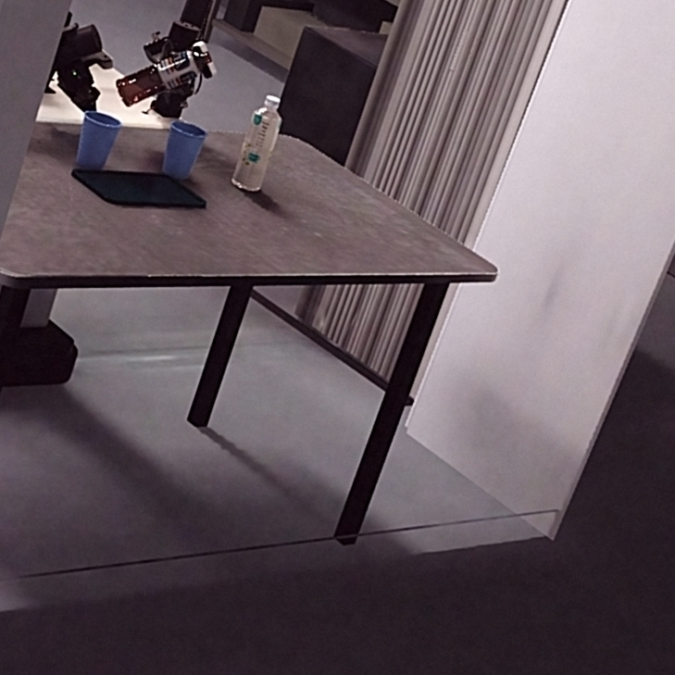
[request] checking depth order, the blue cup near 98,151 or the point at 285,141 nearer the camera?
[reply] the blue cup near 98,151
[request] What distance separates the point at 192,73 from the camera?
[reply] 4.51 m
[request] Depth of the dark tray near 143,188 from the viewer?
[reply] 4.47 m
[request] How far away from the viewer does the point at 94,195 sit?
[reply] 4.35 m
[request] Please tell me the depth of the point at 345,183 as seen from the camera.
[reply] 5.01 m
